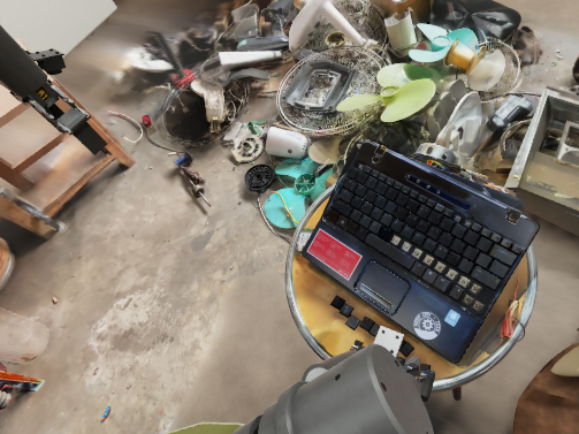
Please give distance of the black laptop seen at 472,263 from the pale curved scrap seen at 454,124. Report lengths in m.

0.78 m

From where the camera stands, is the black laptop seen at 472,263 or the pale curved scrap seen at 454,124 closer?

The black laptop

For this image, determine the depth of the fan seen at 459,43. Report lengths in m.

1.29 m

Is it the surface at 204,375 or the surface at 341,137 that's closer to the camera?

The surface at 204,375

From the fan seen at 459,43, how far is the surface at 198,402? Report lengths in m.

1.35 m

Going by depth from the camera, is the surface at 198,402 the nearer one relative to the surface at 386,267? (Y/N)

N

